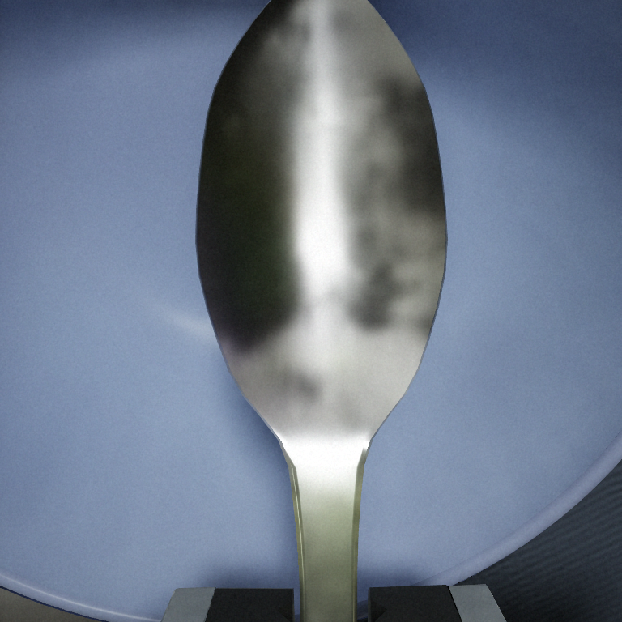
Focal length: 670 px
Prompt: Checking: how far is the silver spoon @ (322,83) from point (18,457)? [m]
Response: Estimated: 0.094 metres.

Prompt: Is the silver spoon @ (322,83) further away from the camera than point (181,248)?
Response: nope

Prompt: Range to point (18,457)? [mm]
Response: Roughly 130 millimetres.

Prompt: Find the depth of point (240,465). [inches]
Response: 5.8 inches.

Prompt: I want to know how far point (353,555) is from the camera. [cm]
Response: 7.6 centimetres.

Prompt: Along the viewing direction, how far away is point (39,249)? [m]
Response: 0.151 metres, roughly.

